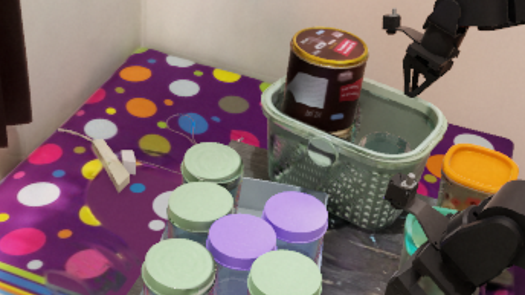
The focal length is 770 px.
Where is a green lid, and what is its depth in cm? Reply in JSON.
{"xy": [286, 277], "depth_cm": 99.2}
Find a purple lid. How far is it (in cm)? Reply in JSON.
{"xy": [232, 251], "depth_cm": 102.7}
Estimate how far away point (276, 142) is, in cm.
129.4
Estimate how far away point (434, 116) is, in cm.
131.4
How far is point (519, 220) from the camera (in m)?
0.705
